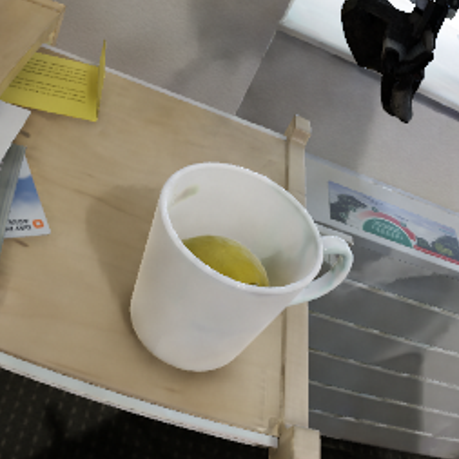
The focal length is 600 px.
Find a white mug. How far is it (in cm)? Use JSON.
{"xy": [187, 309], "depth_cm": 30.8}
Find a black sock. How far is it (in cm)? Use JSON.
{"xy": [385, 40], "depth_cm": 51.7}
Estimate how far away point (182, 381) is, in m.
0.349
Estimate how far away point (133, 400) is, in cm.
32.8
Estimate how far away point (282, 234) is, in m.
0.366
